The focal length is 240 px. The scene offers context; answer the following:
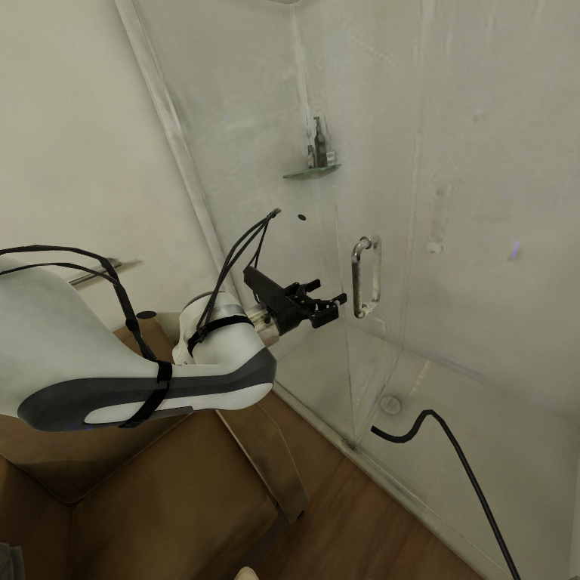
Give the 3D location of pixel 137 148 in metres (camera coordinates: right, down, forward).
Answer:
(-0.581, -0.538, 0.896)

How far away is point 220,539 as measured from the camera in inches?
26.56

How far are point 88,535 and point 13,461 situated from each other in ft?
1.10

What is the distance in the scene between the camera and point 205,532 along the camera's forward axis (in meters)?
0.69

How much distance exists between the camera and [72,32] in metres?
0.72

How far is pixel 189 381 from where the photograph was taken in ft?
0.76

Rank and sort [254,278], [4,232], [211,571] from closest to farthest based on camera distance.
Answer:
[254,278] < [211,571] < [4,232]

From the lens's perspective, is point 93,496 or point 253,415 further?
point 93,496

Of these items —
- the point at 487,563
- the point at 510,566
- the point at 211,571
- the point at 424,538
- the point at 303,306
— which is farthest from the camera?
the point at 424,538

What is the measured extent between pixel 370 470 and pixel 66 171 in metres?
1.72

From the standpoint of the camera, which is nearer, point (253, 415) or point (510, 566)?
point (510, 566)

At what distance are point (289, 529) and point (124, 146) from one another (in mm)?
1688

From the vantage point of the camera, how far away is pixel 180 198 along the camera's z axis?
3.430ft

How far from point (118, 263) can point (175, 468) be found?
786mm

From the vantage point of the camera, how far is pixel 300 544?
97.8cm

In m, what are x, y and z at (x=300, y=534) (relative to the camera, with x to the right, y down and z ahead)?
(0.047, 1.038, 1.003)

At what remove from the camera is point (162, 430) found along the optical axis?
3.337 feet

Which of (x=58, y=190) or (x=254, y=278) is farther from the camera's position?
(x=58, y=190)

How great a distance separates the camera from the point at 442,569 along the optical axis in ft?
2.82

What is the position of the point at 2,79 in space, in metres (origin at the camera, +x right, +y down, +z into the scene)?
(-0.801, -0.586, 0.658)

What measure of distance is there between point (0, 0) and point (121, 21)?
0.942 ft

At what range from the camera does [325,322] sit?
466 mm

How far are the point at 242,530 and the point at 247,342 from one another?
2.482 feet
